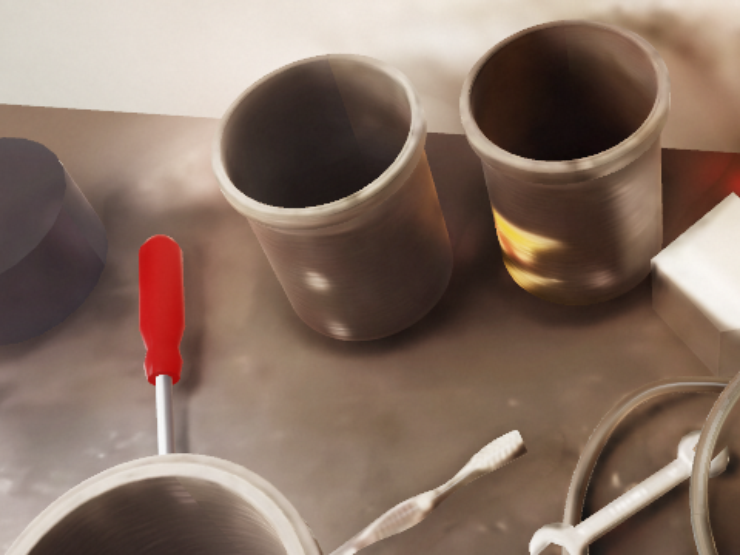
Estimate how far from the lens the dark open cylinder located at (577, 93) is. around 58.5cm
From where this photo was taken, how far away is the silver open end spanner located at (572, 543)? around 50.8cm
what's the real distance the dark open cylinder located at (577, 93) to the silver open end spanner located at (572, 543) around 23.6cm
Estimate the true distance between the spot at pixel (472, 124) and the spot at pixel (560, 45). around 7.4cm
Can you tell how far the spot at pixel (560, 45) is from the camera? around 55.8cm
